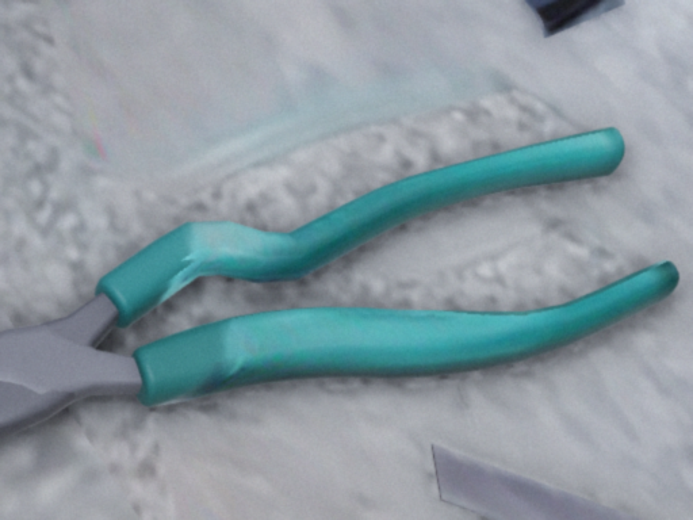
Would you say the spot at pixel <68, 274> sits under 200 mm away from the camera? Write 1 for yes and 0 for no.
0
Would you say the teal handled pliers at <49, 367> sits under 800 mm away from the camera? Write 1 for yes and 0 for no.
1
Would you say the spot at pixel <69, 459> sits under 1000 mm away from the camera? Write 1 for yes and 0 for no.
1
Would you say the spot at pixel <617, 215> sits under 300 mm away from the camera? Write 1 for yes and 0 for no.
0
